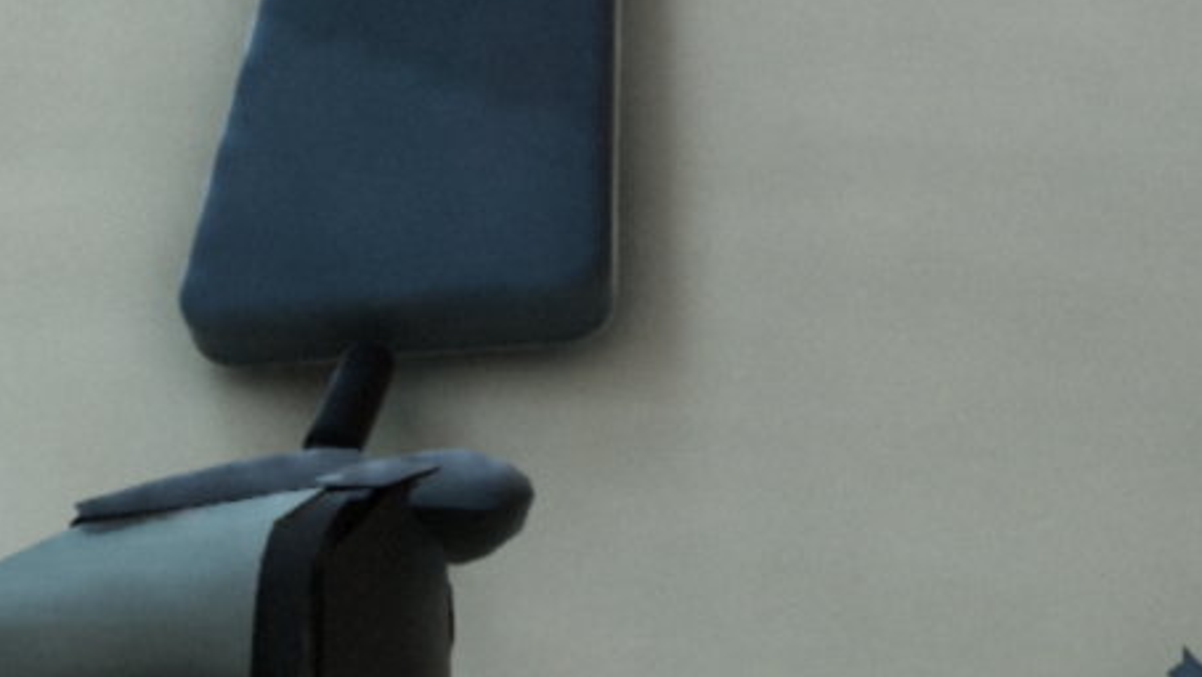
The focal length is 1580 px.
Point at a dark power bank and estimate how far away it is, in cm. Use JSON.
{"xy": [441, 38], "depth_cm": 23.7}
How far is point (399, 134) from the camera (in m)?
0.222
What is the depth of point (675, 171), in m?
0.233
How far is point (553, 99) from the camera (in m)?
0.227
